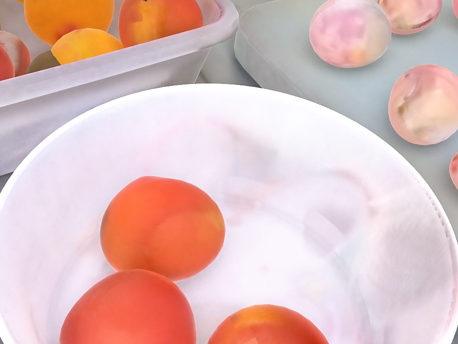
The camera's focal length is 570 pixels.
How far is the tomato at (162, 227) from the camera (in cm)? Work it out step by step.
Physical span ~ 5.9 cm
Edges: (102, 217), (224, 239)
Span in pixels = sqrt((224 - 102)**2 + (239 - 217)**2) = 124 px
Depth = focal length * physical span / span in pixels = 570 * 5.9 / 124 = 27.1 cm
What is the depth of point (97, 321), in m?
0.220
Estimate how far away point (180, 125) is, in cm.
30.8
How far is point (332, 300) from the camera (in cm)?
29.4
